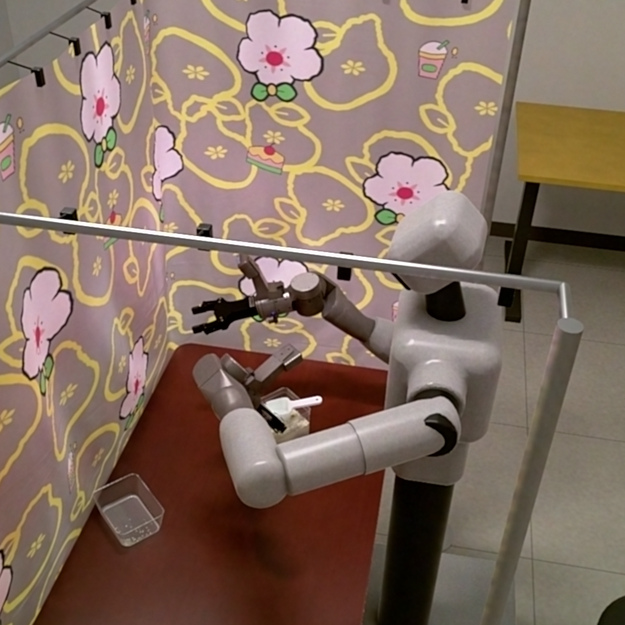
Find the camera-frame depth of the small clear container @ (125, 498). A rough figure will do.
~1.8m
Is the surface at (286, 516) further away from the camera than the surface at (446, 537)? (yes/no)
No
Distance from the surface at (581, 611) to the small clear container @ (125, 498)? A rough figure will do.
~1.4m
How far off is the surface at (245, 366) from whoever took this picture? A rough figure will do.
~2.1m
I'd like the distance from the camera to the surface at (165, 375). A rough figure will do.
~2.1m
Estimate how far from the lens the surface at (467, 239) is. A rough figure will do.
~1.4m
